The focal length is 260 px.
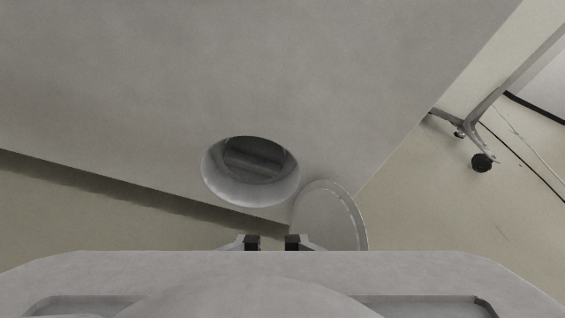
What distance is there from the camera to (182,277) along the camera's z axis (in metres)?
0.10

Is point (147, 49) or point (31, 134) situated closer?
point (147, 49)

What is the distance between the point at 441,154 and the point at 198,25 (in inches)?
32.09

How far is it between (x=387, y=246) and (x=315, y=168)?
0.23 m

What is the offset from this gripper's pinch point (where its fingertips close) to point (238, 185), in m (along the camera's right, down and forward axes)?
(-0.044, -0.026, 0.131)

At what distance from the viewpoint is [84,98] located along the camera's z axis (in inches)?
8.14

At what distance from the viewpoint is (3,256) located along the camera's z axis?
0.21 m

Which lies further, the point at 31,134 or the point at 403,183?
the point at 403,183

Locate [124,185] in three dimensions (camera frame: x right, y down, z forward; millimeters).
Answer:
(-183, 30, 305)

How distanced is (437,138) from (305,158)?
0.81 meters

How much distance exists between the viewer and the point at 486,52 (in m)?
0.74

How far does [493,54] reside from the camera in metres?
0.74

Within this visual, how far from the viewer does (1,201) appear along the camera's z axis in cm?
24.4

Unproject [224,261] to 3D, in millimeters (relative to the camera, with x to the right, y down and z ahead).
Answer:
(-24, 43, 111)

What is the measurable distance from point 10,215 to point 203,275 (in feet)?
0.84

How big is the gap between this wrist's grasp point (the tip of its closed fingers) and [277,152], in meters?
0.11

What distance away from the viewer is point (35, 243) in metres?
0.23

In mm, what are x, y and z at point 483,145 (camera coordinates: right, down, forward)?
(612, -42, 803)

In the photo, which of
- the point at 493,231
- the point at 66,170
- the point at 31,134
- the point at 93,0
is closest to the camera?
the point at 93,0

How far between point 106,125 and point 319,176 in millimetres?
192

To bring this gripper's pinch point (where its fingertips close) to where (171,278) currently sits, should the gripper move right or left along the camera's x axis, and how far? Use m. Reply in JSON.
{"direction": "left", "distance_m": 0.035}

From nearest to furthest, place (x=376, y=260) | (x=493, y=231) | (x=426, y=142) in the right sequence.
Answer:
(x=376, y=260) < (x=493, y=231) < (x=426, y=142)

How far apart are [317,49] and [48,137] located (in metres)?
0.24

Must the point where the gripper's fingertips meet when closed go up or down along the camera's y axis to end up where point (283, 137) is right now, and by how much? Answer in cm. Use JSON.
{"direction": "up", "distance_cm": 7.6}

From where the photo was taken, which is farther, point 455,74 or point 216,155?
point 216,155

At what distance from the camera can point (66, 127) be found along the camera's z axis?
0.741 ft

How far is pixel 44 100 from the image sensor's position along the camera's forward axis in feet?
0.69
